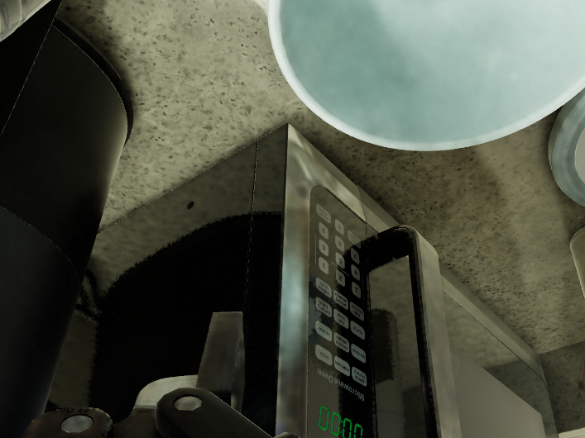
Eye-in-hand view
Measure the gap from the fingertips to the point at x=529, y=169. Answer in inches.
15.6

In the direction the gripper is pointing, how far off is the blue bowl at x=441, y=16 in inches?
10.8

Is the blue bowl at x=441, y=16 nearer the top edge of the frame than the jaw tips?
yes

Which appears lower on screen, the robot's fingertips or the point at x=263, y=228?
the robot's fingertips

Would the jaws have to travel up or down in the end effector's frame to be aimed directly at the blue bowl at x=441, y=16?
up

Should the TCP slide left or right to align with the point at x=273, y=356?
left

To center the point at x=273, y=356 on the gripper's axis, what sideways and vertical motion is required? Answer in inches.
left by 1.7, then down by 4.2

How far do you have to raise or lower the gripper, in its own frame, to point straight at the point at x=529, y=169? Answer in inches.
down by 1.8

